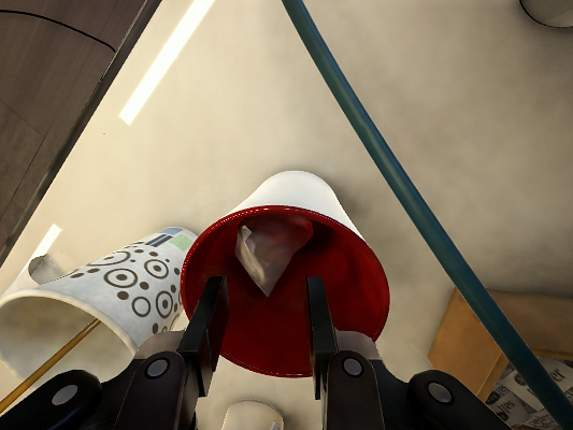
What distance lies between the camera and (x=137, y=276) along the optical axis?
0.465 feet

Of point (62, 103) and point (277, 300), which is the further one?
point (62, 103)

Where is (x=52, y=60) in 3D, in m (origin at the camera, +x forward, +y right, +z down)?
(0.985, -0.995, -0.652)

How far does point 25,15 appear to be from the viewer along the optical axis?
934 millimetres

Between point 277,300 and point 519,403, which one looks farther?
point 519,403

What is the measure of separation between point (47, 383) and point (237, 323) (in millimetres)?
84

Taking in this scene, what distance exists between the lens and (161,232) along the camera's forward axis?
0.669ft

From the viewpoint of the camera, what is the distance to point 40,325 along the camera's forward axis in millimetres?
145

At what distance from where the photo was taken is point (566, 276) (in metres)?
0.205

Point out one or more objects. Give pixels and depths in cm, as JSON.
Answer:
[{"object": "cable", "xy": [478, 295], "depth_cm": 9.1}]

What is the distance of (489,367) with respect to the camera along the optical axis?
0.560 ft

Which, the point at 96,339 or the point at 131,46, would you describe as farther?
the point at 131,46

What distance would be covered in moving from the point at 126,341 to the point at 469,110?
0.822ft

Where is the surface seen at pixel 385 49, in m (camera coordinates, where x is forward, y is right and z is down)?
(0.160, 0.066, -0.110)

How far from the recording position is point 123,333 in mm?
112

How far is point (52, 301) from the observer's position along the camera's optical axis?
0.486 feet

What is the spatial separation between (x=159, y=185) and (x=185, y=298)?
0.140 m

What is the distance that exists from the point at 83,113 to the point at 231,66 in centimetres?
18.7
